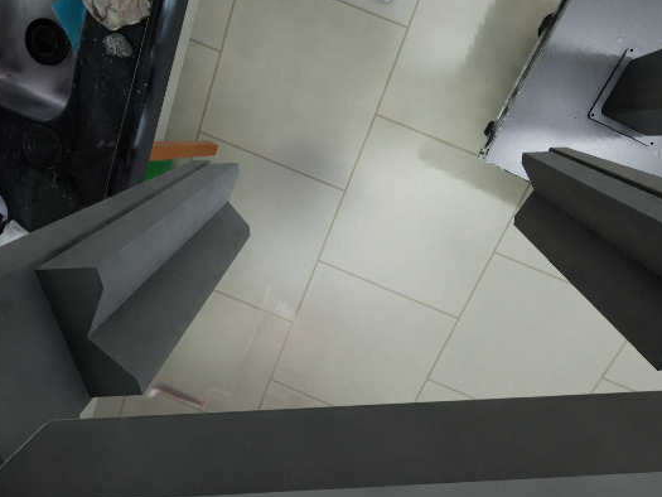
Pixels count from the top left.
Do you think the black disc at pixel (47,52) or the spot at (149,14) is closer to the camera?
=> The spot at (149,14).
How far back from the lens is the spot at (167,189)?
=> 7.9 cm.
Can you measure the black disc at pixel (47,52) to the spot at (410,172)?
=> 103.5 cm.
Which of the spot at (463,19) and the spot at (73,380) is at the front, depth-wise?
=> The spot at (73,380).
